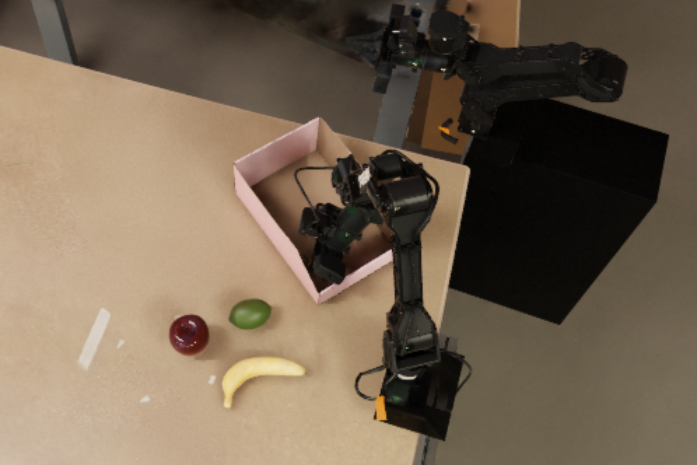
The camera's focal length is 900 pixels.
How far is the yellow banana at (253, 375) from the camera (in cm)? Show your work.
Actual span ≈ 13.2 cm
Edge pixels: (223, 389), (289, 360)
Apparent span = sqrt((289 - 223)^2 + (389 - 360)^2) = 72 px
Distance from the camera = focal length * actual span / apparent span = 900 * 13.2 / 72 = 165.0 cm
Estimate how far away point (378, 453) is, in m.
1.618
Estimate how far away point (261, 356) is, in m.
1.699
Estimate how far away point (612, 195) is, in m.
1.966
